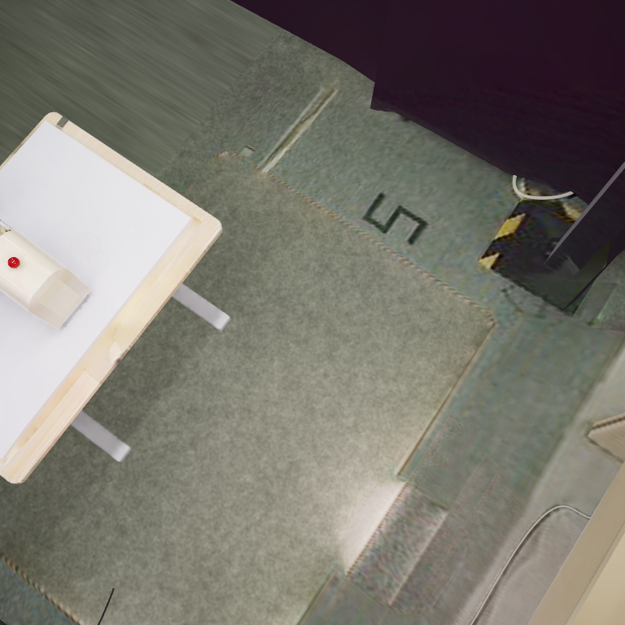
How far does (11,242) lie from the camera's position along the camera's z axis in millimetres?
1491

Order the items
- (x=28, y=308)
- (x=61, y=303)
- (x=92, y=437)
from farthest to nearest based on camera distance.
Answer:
(x=92, y=437)
(x=61, y=303)
(x=28, y=308)

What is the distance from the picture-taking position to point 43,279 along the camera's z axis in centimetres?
146.0

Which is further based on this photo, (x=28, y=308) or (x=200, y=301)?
(x=200, y=301)

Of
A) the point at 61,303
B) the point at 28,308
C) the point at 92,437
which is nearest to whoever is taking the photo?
the point at 28,308

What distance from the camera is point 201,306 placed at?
92.14 inches

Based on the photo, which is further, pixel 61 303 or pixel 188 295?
pixel 188 295

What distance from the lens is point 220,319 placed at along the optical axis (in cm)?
232.5

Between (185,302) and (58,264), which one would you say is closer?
(58,264)

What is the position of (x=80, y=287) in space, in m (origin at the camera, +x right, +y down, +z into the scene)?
(-0.546, -0.058, 1.600)

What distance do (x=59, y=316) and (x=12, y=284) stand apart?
0.513ft

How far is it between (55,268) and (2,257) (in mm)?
120

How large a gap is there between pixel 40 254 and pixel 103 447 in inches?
36.45

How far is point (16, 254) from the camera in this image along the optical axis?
4.858ft

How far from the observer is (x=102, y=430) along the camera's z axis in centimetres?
223.5

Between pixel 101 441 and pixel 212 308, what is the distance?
56.9 centimetres

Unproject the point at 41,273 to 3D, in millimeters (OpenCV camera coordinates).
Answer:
(-582, -83, 1464)

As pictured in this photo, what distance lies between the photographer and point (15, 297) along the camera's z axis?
1472 mm

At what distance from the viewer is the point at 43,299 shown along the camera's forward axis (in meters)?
1.496

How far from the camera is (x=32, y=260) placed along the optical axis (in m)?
1.475

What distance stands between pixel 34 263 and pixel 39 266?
1.4 cm

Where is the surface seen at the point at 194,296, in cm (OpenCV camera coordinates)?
(-40.9, -5.5, 235.1)

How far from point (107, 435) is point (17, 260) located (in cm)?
92.6
